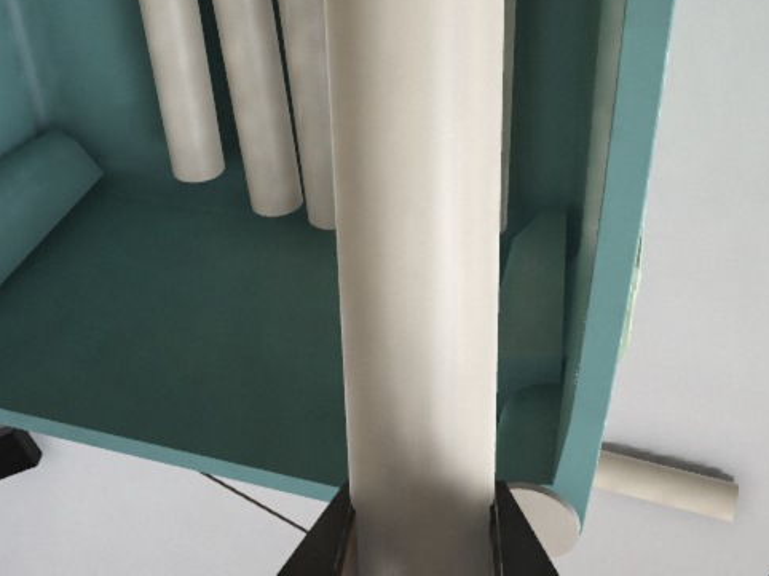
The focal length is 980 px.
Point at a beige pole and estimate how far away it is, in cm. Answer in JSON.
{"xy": [388, 35], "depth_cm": 7.9}
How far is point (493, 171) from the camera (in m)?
0.089
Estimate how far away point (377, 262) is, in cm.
8.8
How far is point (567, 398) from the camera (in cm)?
21.9
